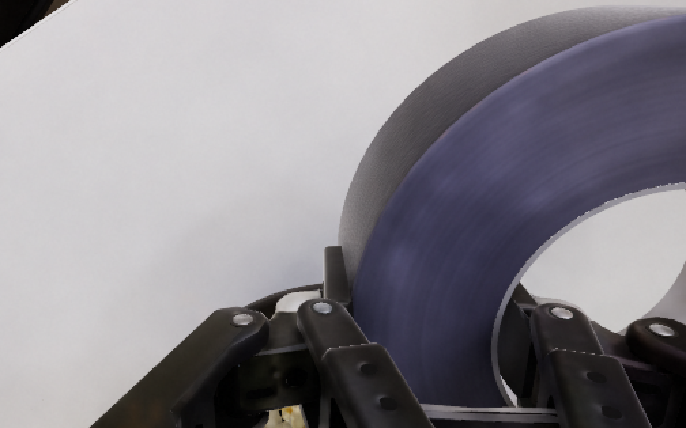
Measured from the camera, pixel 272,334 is 12.2cm away.
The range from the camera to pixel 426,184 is 12.3cm.
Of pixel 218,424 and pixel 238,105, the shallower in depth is pixel 218,424.
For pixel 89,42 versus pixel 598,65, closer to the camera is pixel 598,65.
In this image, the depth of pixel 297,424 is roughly 30.5cm.
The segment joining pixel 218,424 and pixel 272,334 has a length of 2.3cm.
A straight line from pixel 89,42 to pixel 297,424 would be 23.5cm long.
